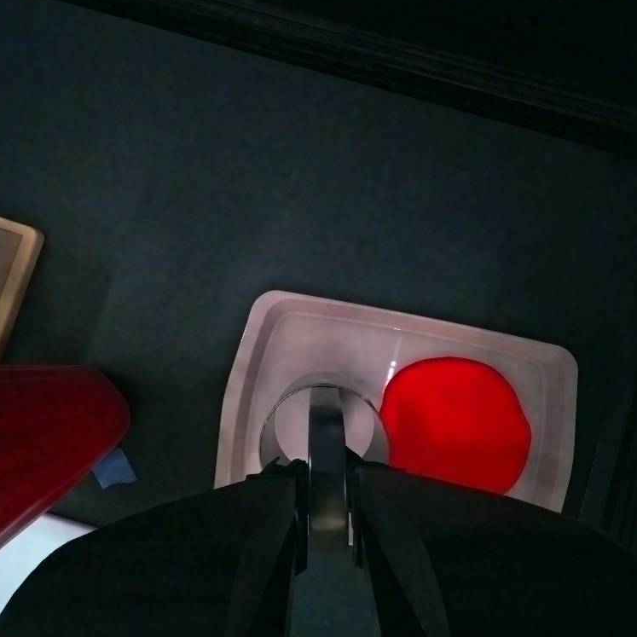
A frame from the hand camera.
1. Distance of the steel biscuit cutter seen at column 324, row 386 from the lens? In cm, please.
12.2 cm.
2. Can you measure the steel biscuit cutter seen at column 324, row 386 to point column 118, row 358? In cm, please.
15.9 cm.
3. Next, the distance between point column 122, row 414 and point column 419, row 426. In cm, please.
18.8 cm.
4. What's the camera's distance to point column 611, row 332? In cm, please.
19.9 cm.
5. Determine whether point column 118, row 358 is positioned at a distance of less than 9.2 cm from the camera.
No.
